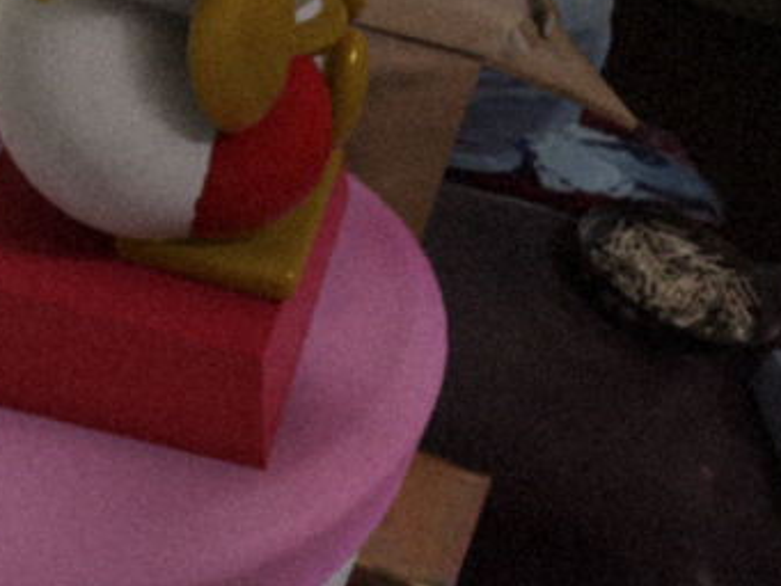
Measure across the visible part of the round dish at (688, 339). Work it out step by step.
Real span ~ 14.0 cm
Edges: (578, 224), (771, 340)
Span in pixels = sqrt((771 - 578)**2 + (340 - 224)**2) = 225 px
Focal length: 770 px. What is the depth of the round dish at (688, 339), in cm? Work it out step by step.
Distance from the camera = focal length * real span / span in pixels = 770 * 14.0 / 225 = 47.9 cm
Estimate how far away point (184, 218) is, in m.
0.104
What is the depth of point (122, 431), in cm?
10.8
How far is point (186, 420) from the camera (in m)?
0.108
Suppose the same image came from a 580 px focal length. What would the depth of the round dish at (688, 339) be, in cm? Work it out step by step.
Distance from the camera = focal length * real span / span in pixels = 580 * 14.0 / 225 = 36.1 cm
